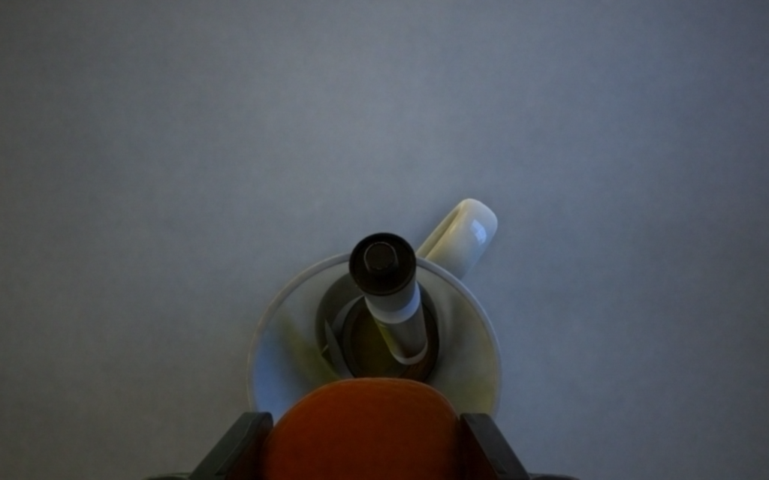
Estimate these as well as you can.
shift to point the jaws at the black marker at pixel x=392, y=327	right by 0.3 inches; up by 0.7 inches
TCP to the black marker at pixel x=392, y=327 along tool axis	2.2 inches
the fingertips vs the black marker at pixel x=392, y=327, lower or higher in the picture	lower
